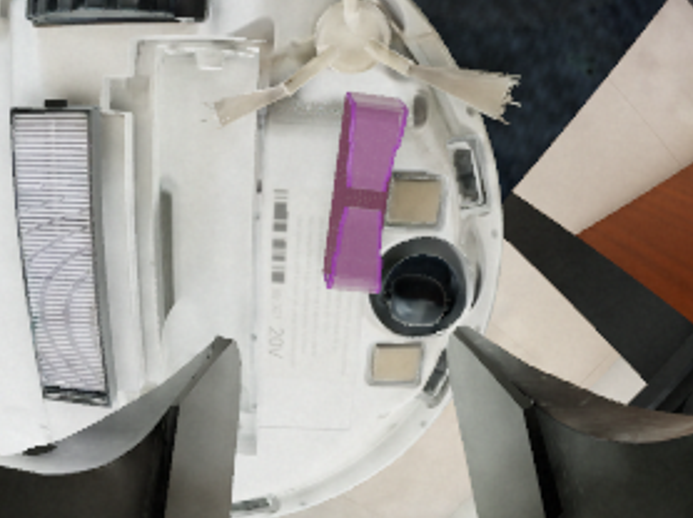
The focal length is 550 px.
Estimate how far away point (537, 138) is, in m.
0.310
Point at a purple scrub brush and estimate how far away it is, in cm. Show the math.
Position in the image: (352, 195)
Opposite edges: (351, 291), (377, 95)
Apparent size = √((377 − 351)² + (291 − 95)²) = 198 px
Physical size ≈ 7.6 cm
Depth = focal length × physical size ÷ apparent size = 550 × 7.6 ÷ 198 = 21.1 cm
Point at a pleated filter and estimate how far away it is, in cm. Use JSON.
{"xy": [83, 352], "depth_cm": 24.9}
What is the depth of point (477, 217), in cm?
25.6
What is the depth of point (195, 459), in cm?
9.7
